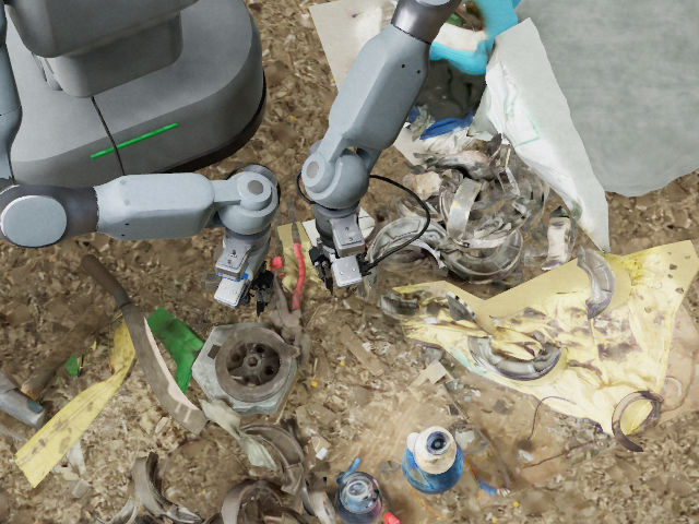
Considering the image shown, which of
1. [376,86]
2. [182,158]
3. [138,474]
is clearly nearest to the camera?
[376,86]

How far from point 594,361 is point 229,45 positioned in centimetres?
83.9

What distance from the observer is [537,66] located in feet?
10.677

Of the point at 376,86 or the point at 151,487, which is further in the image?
the point at 151,487

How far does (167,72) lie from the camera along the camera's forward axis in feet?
10.180

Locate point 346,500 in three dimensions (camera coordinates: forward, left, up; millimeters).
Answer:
(2940, 4, -386)

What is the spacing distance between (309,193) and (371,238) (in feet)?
1.637

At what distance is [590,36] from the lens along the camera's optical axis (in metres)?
3.304

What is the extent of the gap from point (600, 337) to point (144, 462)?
2.706ft

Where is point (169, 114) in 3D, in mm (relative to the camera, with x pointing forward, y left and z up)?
(3093, 306, 252)

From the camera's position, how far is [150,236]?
280.4 cm

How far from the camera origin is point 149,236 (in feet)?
9.196

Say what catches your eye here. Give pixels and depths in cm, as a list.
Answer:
- blue container (430,457): 296.0 cm
- iron pulley wheel (259,354): 309.8 cm
- yellow strip (70,430): 307.4 cm
- curved grey scrap (500,263): 317.1 cm

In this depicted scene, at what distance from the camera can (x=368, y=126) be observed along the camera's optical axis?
8.871ft

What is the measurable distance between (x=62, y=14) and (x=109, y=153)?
48.8 cm

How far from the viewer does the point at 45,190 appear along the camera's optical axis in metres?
2.689

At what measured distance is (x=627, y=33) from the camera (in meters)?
3.286

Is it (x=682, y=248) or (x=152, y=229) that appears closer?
(x=152, y=229)
